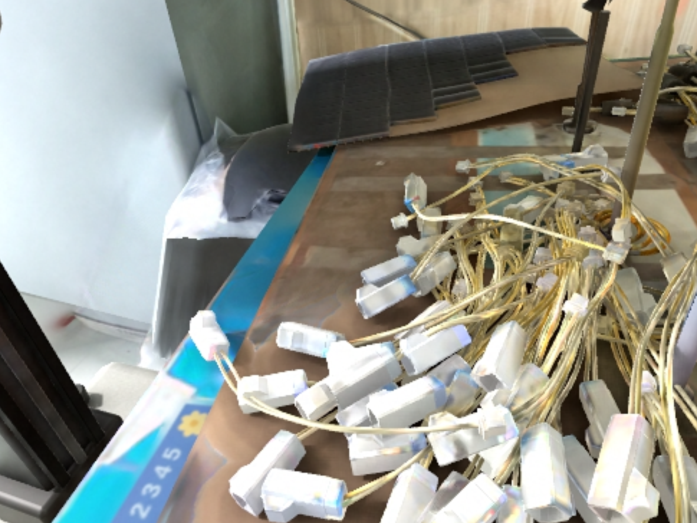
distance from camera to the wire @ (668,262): 20.4 cm
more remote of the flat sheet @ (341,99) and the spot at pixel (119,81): the spot at pixel (119,81)
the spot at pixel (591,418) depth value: 17.0 cm
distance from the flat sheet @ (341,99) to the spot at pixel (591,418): 34.7 cm
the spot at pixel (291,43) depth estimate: 106.3 cm
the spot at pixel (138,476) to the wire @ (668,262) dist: 21.9 cm
